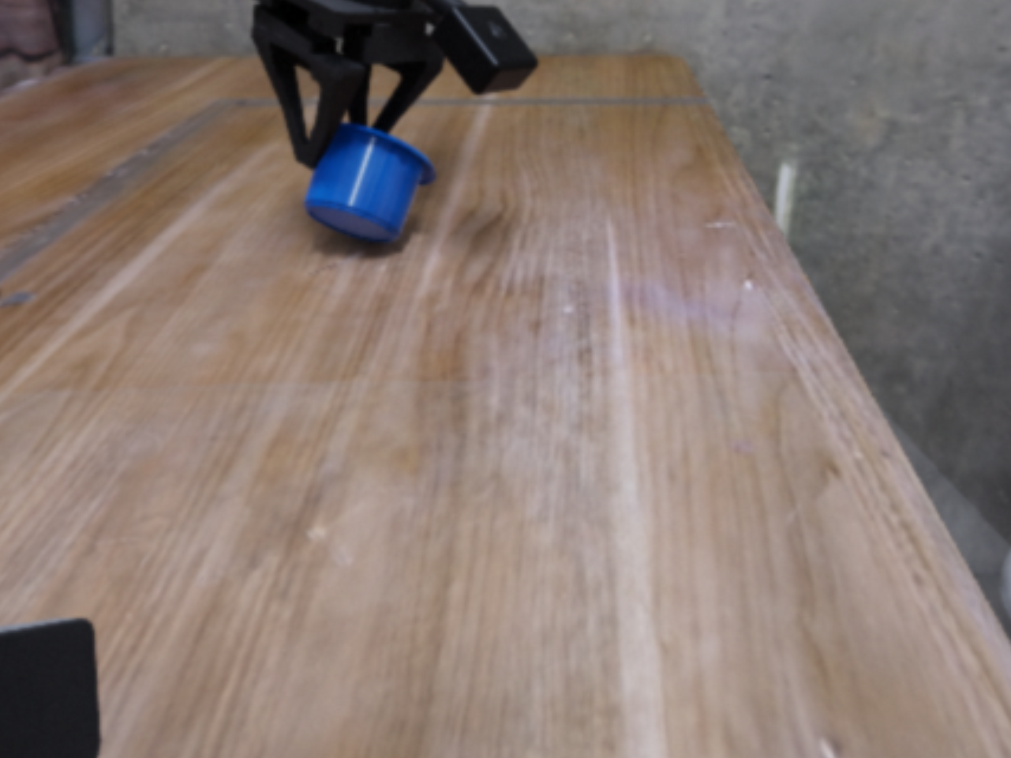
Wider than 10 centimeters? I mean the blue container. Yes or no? no
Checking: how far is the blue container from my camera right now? 45.9 centimeters
